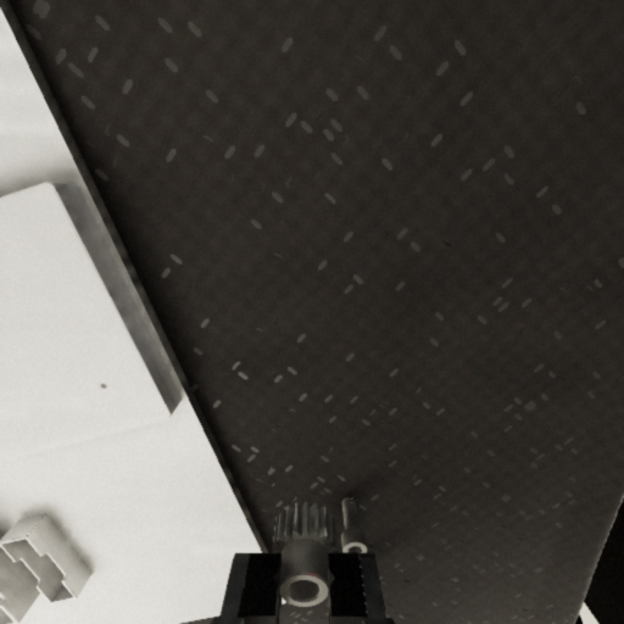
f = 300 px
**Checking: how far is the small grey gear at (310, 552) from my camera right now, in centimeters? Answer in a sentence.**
The z-distance from the camera to the small grey gear at (310, 552) is 9.5 cm.

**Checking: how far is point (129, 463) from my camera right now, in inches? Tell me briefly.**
The distance from the camera to point (129, 463) is 6.5 in.

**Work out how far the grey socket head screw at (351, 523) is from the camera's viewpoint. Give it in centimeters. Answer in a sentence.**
Seen from the camera, the grey socket head screw at (351, 523) lies at a depth of 16.7 cm.

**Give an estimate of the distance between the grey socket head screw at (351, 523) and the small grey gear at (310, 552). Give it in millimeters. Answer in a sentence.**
The estimated distance from the small grey gear at (310, 552) to the grey socket head screw at (351, 523) is 85 mm.

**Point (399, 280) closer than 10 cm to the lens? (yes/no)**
no

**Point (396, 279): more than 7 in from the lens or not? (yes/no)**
no

